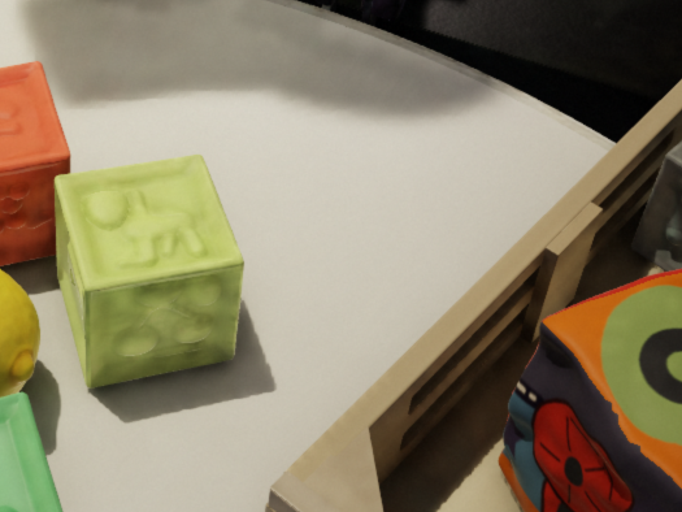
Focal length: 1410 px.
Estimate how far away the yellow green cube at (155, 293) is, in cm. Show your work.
True span ≈ 7.3 cm
Edge pixels: (129, 165), (171, 371)
Apparent span = √((171 - 129)² + (371 - 165)²) = 210 px
Depth = focal length · true span / apparent span = 1410 · 7.3 / 210 = 49.0 cm
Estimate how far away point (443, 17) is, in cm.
77.0
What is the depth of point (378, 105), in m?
0.606
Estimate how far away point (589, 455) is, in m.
0.415
